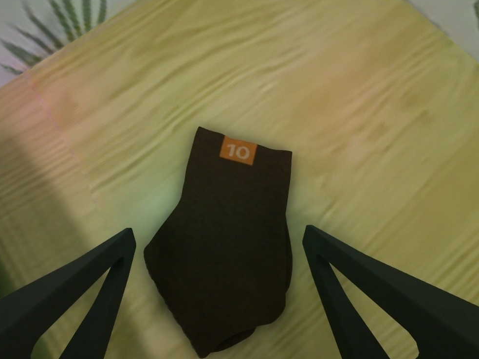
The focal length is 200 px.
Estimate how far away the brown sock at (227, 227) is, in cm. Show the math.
True span ~ 15.0 cm
Endpoints: (194, 351), (251, 142)
Span in the image = sqrt((251 - 194)**2 + (351 - 142)**2) = 217 px
Depth = focal length * true span / span in the image = 200 * 15.0 / 217 = 13.8 cm
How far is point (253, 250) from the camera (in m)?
0.14
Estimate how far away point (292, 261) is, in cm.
15.0
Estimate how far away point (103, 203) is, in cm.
16.0
